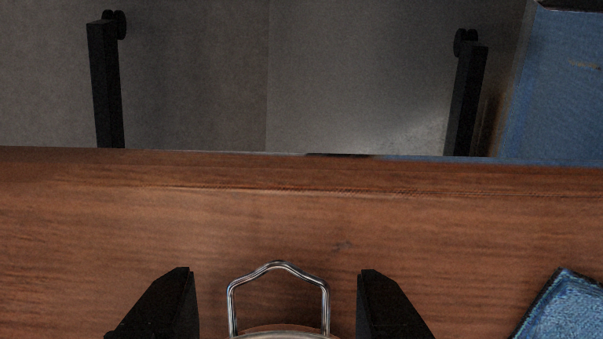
How much approach distance remains between the fingertips and the point at 488,335? Answer in millimeters.
Answer: 34 mm
Work out how far the gripper fingertips are from the point at 491,314. Answer in millimeters.
Answer: 95 mm
Robot self-check: advance 60 mm in gripper direction; still short of the point at 506,182?
Answer: No
how far left right up down to get on the point at 488,335
Answer in millimeters.
Answer: 84 mm right, 40 mm down
